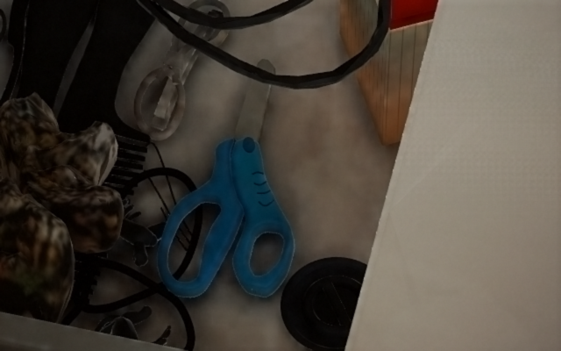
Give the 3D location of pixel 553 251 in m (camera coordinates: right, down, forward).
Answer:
(0.089, 0.025, 0.743)

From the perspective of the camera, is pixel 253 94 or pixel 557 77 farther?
pixel 253 94

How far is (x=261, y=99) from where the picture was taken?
108.6 cm

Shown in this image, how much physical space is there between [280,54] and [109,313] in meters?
0.163

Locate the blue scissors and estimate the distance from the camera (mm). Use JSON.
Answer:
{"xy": [237, 178], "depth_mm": 1057}

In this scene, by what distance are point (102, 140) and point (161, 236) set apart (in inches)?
2.07

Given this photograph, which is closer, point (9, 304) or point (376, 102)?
point (9, 304)

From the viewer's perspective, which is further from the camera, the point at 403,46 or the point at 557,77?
the point at 403,46

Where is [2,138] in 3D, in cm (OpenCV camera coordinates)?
(-12.6, -1.7, 102.5)

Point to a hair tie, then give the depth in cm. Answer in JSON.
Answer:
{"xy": [181, 175], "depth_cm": 106.3}

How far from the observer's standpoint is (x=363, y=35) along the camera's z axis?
105.4 cm

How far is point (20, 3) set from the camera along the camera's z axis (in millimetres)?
1119

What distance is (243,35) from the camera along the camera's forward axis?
1.112 metres

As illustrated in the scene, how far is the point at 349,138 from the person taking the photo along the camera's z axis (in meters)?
1.078

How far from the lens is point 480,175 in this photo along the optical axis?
759 mm

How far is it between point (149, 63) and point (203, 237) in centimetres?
10.3

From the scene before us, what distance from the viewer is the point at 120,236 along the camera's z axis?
1042 mm

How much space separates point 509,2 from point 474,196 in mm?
82

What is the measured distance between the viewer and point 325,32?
1.112m
